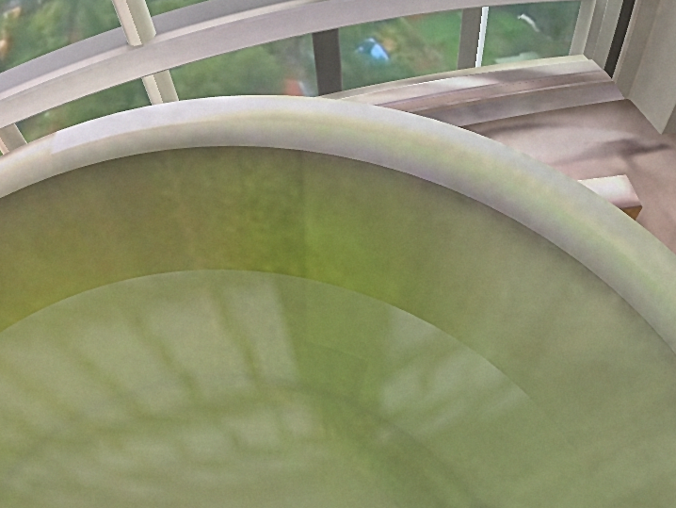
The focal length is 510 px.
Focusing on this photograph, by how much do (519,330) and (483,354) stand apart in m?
0.018

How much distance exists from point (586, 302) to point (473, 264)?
35mm

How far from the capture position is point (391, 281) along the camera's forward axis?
165 mm

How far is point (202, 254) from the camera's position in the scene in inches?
7.04

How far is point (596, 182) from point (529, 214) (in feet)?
0.571

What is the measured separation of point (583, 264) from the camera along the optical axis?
4.76 inches

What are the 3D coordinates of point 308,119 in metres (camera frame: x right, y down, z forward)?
(-0.008, -0.041, 0.153)

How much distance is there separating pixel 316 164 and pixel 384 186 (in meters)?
0.021

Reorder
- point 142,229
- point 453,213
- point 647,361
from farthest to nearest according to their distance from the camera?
point 142,229 → point 453,213 → point 647,361

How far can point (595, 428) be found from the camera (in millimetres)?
131

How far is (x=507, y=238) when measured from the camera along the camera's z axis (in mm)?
134

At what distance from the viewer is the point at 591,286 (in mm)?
121

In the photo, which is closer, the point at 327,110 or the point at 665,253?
the point at 665,253

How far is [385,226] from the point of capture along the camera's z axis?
154 mm

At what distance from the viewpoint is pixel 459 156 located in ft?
0.460

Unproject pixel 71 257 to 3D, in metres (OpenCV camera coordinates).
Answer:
(-0.097, 0.000, 0.170)

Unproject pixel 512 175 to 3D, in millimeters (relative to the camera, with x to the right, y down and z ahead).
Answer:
(48, -22, 136)

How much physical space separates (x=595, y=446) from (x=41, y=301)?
0.200 metres

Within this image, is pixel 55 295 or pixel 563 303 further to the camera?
pixel 55 295

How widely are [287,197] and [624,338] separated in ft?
0.349

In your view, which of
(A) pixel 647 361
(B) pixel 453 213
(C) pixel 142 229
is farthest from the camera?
(C) pixel 142 229

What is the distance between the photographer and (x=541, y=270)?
13.1cm
